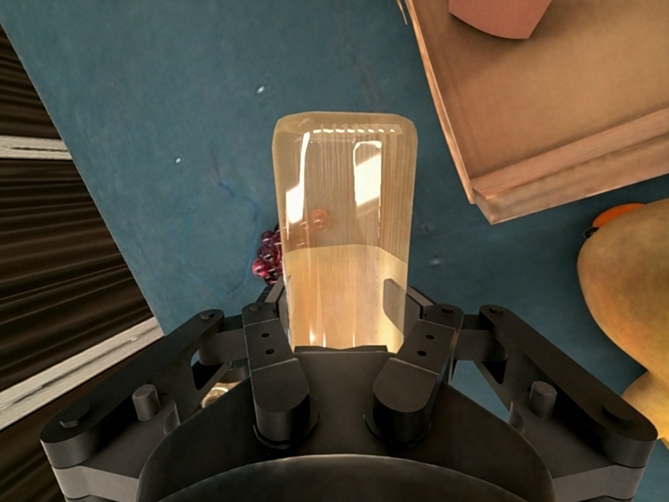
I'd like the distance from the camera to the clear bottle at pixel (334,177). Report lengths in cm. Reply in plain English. The z-distance from the camera to the clear bottle at pixel (334,177) is 9 centimeters.
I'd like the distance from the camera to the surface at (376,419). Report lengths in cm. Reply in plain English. The z-distance from the camera to the surface at (376,419) is 6 centimeters.
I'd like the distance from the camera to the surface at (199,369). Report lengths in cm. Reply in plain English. The z-distance from the camera to the surface at (199,369) is 10 centimeters.
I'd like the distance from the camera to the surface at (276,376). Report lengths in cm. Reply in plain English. The z-distance from the camera to the surface at (276,376) is 6 centimeters.
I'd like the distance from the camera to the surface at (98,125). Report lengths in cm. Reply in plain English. The z-distance from the camera to the surface at (98,125) is 33 centimeters.
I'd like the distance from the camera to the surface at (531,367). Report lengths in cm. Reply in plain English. The z-distance from the camera to the surface at (531,367) is 8 centimeters.
